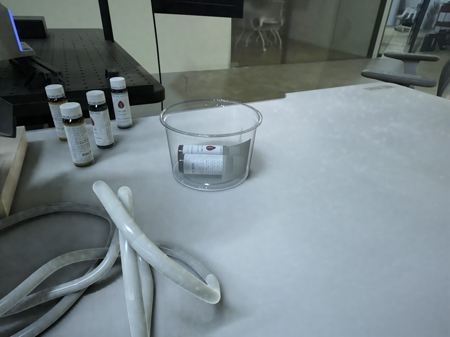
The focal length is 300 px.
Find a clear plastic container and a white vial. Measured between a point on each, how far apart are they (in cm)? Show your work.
Clear plastic container: at (198, 125), depth ≈ 39.9 cm
White vial: at (117, 97), depth ≈ 45.3 cm
Offset in the image plane ≈ 13.7 cm
Depth offset = 45.3 - 39.9 = 5.4 cm
Distance = √(offset in the image plane² + depth offset²) = √(13.7² + 5.4²) = 14.7 cm
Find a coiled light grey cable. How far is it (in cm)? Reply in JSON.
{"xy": [135, 246], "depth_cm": 13.9}
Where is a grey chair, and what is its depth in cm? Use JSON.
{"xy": [408, 73], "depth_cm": 146.5}
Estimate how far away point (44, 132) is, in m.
0.47
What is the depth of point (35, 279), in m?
0.19
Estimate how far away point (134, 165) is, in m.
0.38
